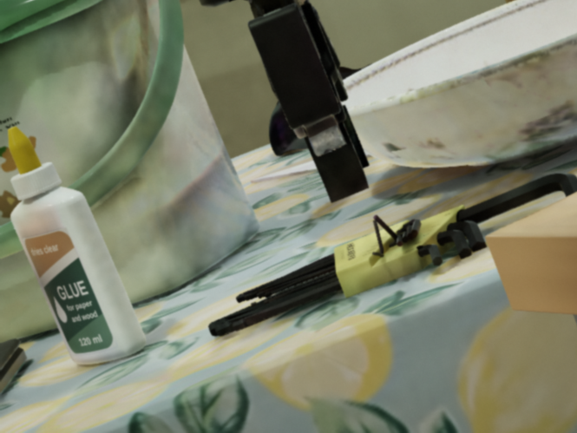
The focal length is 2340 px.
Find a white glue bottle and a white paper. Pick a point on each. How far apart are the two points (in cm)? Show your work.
White glue bottle: at (77, 275), depth ≈ 132.7 cm
White paper: at (289, 169), depth ≈ 182.6 cm
Offset across the image ≈ 12.7 cm
Depth offset = 182.6 - 132.7 = 49.9 cm
Straight-line distance = √(offset across the image² + depth offset²) = √(12.7² + 49.9²) = 51.5 cm
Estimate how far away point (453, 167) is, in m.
1.543
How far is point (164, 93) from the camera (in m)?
1.456
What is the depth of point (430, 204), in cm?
143.6
